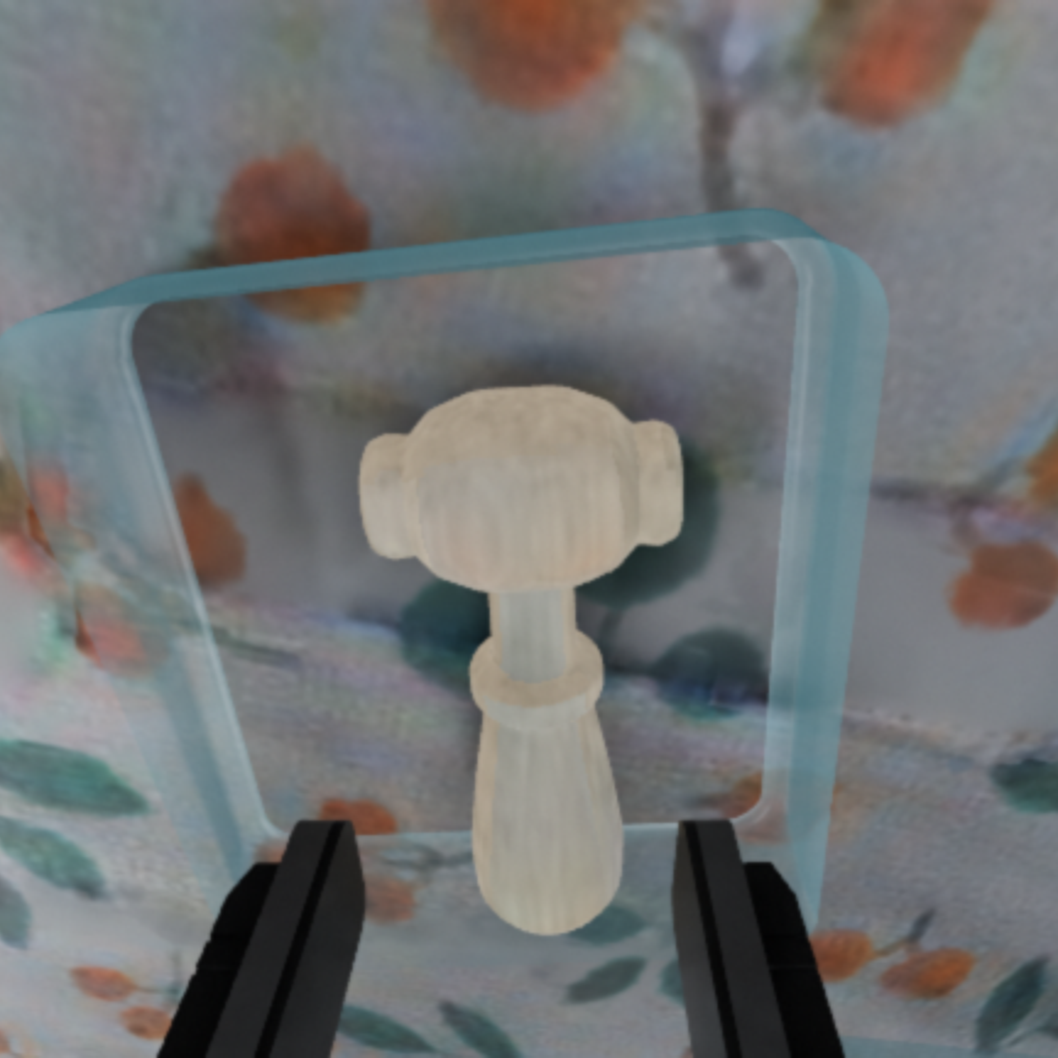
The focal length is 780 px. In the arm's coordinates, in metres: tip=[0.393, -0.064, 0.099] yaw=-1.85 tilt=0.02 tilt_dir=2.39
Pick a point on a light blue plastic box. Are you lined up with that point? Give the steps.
Light blue plastic box: pixel (77, 366)
Spot straight below the gripper: (526, 739)
Gap right in the picture ≈ -0.067 m
Gap up in the picture ≈ 0.061 m
Picture right, in the arm's axes = (cos(yaw), sin(yaw)) = (cos(-1.85), sin(-1.85)) = (-0.276, -0.961)
Picture up, in the arm's axes = (-sin(yaw), cos(yaw)) = (0.961, -0.276)
Move = gap right × picture right + gap up × picture up = -0.067 × (-0.276, -0.961) + 0.061 × (0.961, -0.276) = (0.077, 0.048) m
Goal = tip + move = (0.393, -0.064) + (0.077, 0.048) = (0.470, -0.016) m
Length of the move = √(0.077² + 0.048²) = 0.091 m
Lined up (within 0.02 m)? 0.091 ≥ 0.02, so no
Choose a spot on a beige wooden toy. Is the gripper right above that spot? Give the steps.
Beige wooden toy: pixel (537, 498)
Spot straight below the gripper: (526, 739)
Gap right in the picture ≈ 0.003 m
Gap up in the picture ≈ 0.050 m
Picture right, in the arm's axes = (cos(yaw), sin(yaw)) = (cos(-1.85), sin(-1.85)) = (-0.276, -0.961)
Picture up, in the arm's axes = (-sin(yaw), cos(yaw)) = (0.961, -0.276)
Move = gap right × picture right + gap up × picture up = 0.003 × (-0.276, -0.961) + 0.050 × (0.961, -0.276) = (0.047, -0.017) m
Goal = tip + move = (0.393, -0.064) + (0.047, -0.017) = (0.440, -0.081) m
Length of the move = √(0.047² + (-0.017)²) = 0.050 m
Lined up (within 0.02 m)? 0.050 ≥ 0.02, so no
